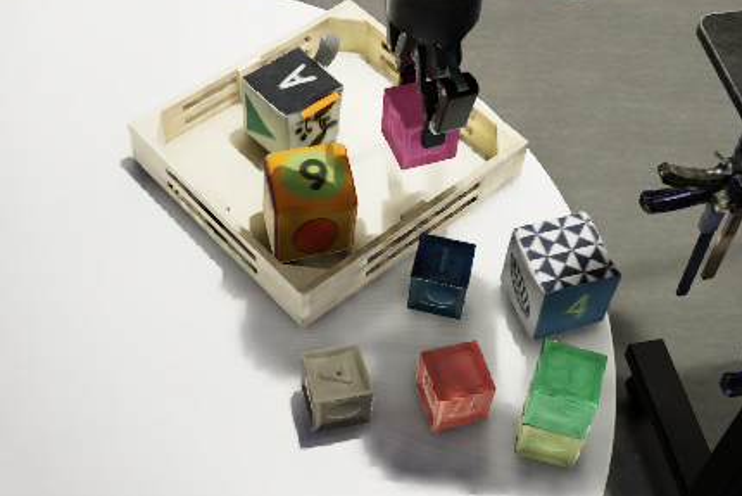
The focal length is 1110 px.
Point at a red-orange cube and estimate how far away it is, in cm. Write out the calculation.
Position in the image: (447, 391)
Opposite edges: (446, 346), (465, 423)
Size in the image = sqrt((465 - 446)^2 + (423 - 346)^2) = 79 px
Real size: about 7.4 cm
Depth = focal length * real size / size in the image = 1110 * 7.4 / 79 = 104.0 cm
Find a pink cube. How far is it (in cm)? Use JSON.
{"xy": [402, 146], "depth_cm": 98.1}
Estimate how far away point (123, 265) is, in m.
1.101
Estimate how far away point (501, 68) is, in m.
2.325
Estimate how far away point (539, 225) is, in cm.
103.5
